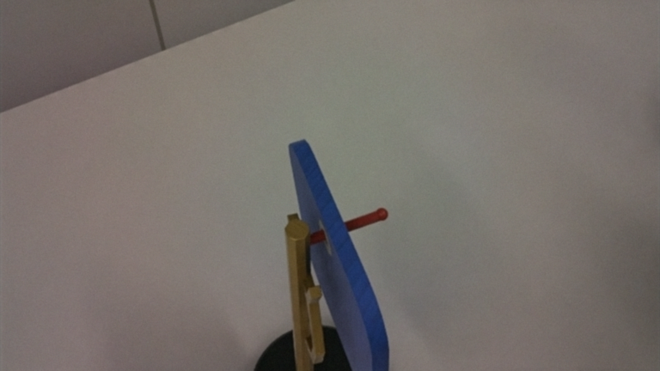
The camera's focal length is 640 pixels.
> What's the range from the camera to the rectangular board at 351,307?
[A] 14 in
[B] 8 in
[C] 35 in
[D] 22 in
B
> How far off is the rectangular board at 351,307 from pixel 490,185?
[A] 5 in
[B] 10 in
B
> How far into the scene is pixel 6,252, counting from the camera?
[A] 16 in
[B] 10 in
A
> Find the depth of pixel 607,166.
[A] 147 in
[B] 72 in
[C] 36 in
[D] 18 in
D
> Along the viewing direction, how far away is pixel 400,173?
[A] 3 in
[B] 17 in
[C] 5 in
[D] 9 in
B
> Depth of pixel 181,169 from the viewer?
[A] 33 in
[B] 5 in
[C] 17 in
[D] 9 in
C
